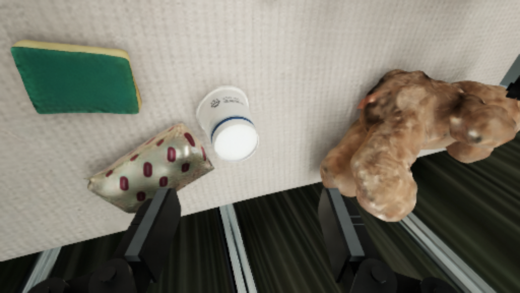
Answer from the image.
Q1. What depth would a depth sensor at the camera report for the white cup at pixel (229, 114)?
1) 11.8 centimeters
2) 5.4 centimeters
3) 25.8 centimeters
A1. 3

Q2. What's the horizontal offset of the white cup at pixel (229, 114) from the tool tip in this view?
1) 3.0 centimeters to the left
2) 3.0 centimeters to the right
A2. 1

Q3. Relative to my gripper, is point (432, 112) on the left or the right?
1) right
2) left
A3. 1

